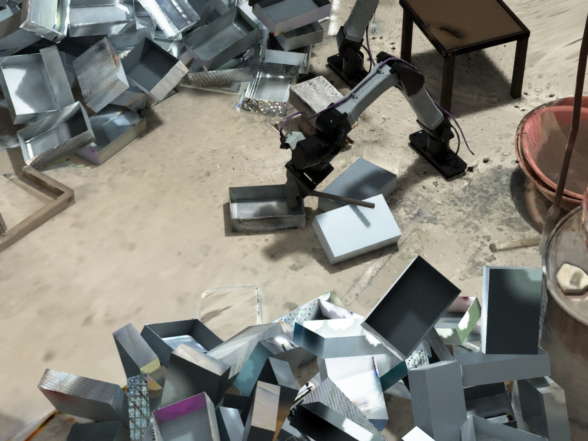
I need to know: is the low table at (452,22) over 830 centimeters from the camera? No
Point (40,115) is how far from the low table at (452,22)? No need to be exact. ~123 centimeters
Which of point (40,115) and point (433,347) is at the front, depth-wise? Point (433,347)
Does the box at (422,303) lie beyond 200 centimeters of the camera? Yes
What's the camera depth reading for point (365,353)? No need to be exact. ~349 centimeters
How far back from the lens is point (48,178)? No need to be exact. ~416 centimeters
